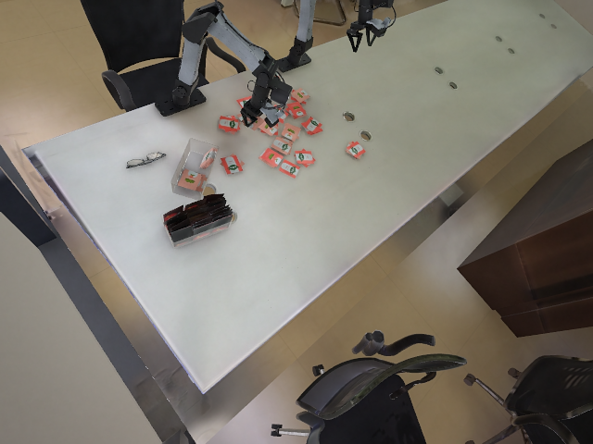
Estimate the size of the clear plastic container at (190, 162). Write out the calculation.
Actual span ≈ 22.3 cm
Edges: (183, 196), (204, 141)
Span in the image = √((204 − 183)² + (196 − 141)²) = 59 px
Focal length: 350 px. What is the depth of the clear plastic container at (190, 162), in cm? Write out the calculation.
Distance from the camera = focal length × actual span / span in the image = 350 × 22.3 / 59 = 132.3 cm
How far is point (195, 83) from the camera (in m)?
1.318
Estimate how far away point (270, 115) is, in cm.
128.0
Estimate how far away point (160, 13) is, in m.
1.676
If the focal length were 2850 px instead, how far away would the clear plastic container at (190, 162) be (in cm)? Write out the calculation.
Distance from the camera = focal length × actual span / span in the image = 2850 × 22.3 / 59 = 1077.2 cm
